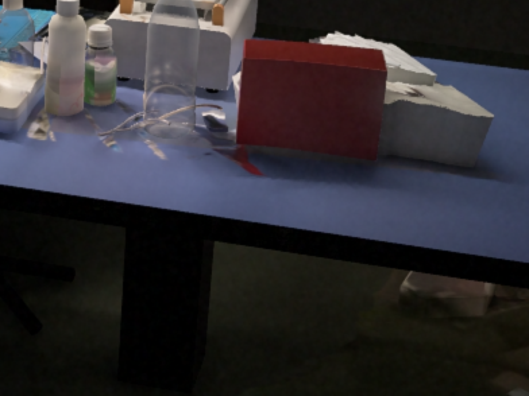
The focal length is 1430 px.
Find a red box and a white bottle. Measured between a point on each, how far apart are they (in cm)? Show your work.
Red box: pixel (289, 104), depth ≈ 172.9 cm
White bottle: pixel (58, 97), depth ≈ 184.1 cm
Gap in the image plane ≈ 28.3 cm
Depth gap = 184.1 − 172.9 = 11.2 cm
Distance = √(gap in the image plane² + depth gap²) = √(28.3² + 11.2²) = 30.4 cm
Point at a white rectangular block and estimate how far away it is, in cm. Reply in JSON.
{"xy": [2, 107], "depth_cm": 177.7}
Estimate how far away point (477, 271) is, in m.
1.573
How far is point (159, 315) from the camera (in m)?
2.577
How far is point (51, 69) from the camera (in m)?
1.833
